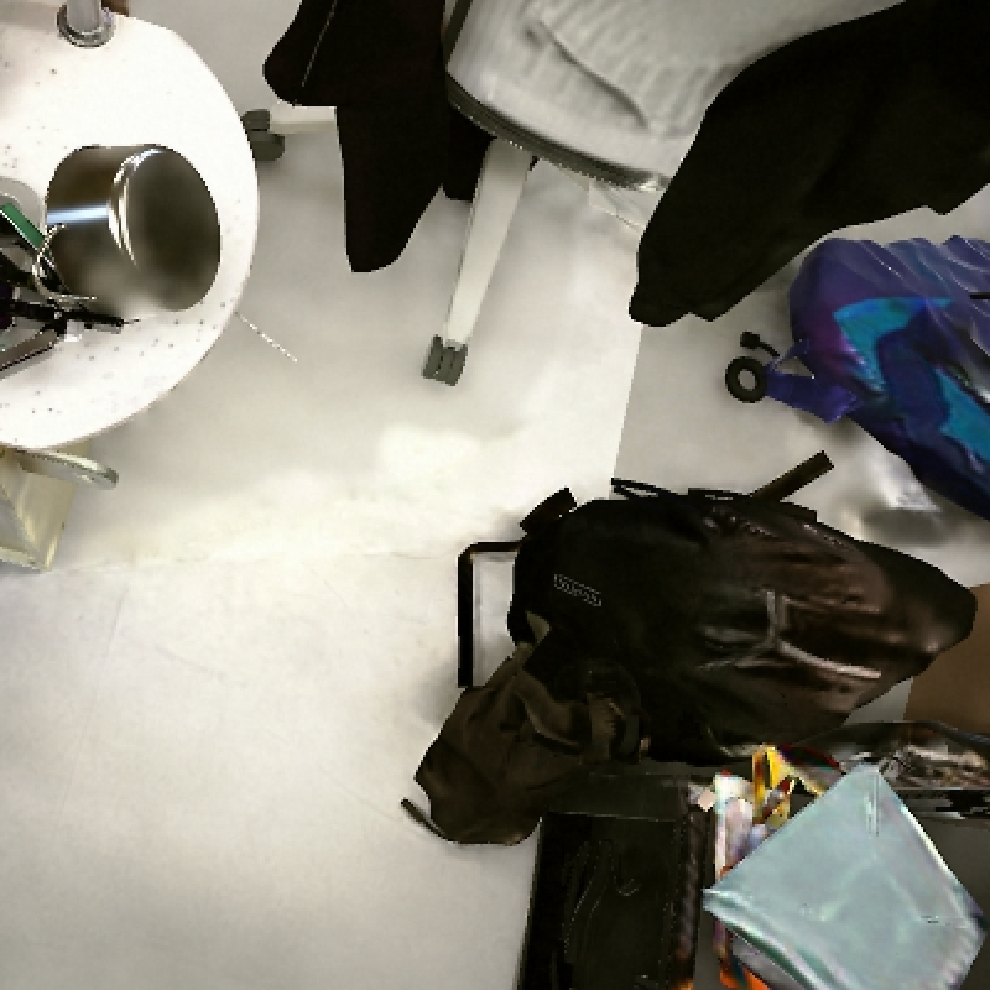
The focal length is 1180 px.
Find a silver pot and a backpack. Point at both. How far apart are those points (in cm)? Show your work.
Silver pot: at (159, 233), depth ≈ 82.6 cm
Backpack: at (721, 619), depth ≈ 120.0 cm
Offset in the image plane ≈ 56.6 cm
Depth offset = 120.0 − 82.6 = 37.4 cm
Straight-line distance = √(offset in the image plane² + depth offset²) = √(56.6² + 37.4²) = 67.8 cm
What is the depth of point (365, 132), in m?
1.198
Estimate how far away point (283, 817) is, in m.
1.423
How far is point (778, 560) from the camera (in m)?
1.170
